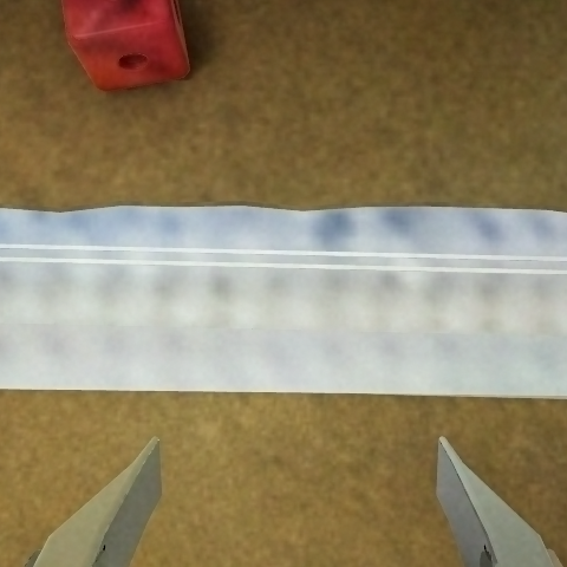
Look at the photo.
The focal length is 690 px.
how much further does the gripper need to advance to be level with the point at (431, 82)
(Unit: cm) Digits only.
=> 7.1
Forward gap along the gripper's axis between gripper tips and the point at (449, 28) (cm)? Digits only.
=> 8.0
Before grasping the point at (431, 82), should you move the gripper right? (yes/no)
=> Yes
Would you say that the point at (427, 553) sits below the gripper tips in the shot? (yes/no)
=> Yes
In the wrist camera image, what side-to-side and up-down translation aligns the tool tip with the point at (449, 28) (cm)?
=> right by 5.3 / up by 12.9
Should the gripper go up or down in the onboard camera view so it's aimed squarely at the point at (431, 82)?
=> up
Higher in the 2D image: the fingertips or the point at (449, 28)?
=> The point at (449, 28)
